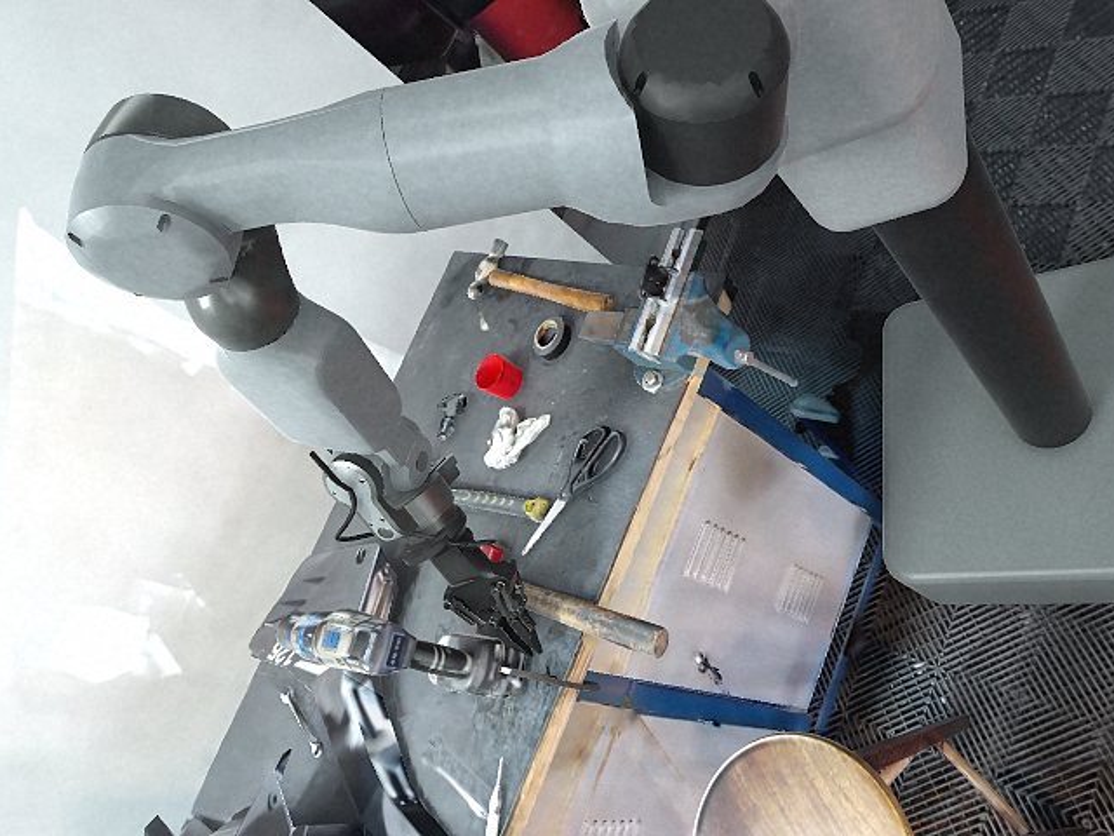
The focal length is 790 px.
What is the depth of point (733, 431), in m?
1.17
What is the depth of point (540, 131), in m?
0.46
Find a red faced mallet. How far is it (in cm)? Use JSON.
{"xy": [622, 629], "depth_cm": 85.5}
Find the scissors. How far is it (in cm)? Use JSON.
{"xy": [587, 464], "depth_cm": 99.4}
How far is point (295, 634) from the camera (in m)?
0.83
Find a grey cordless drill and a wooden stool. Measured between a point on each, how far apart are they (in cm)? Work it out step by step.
Grey cordless drill: pixel (382, 645), depth ≈ 77.1 cm
Wooden stool: pixel (839, 802), depth ≈ 86.6 cm
Gap across the image ≈ 50.9 cm
Depth gap = 86.6 - 77.1 = 9.5 cm
Total distance = √(gap across the image² + depth gap²) = √(50.9² + 9.5²) = 51.8 cm
